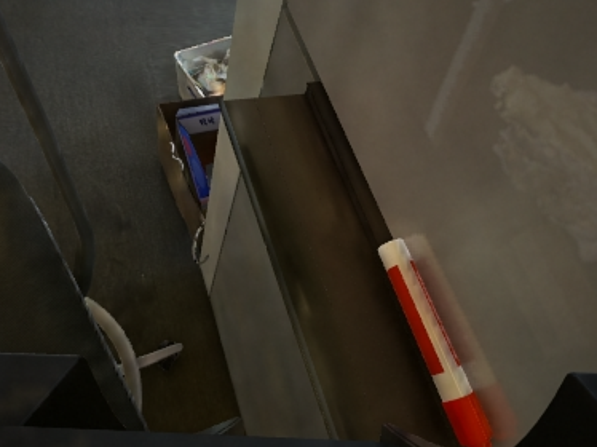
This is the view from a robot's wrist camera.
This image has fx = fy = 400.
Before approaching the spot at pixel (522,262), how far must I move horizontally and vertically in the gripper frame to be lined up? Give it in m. 0.090m to the right, then 0.044m up.
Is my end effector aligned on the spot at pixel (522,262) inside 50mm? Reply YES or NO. NO.
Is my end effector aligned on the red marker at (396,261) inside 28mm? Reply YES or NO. NO.
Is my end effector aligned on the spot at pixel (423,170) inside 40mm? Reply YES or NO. NO.
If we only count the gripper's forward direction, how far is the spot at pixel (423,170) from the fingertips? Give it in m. Approx. 0.113m.
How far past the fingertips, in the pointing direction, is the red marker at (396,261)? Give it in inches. Approx. 4.2in.
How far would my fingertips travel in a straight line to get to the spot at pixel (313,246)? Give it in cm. Approx. 12.8cm.
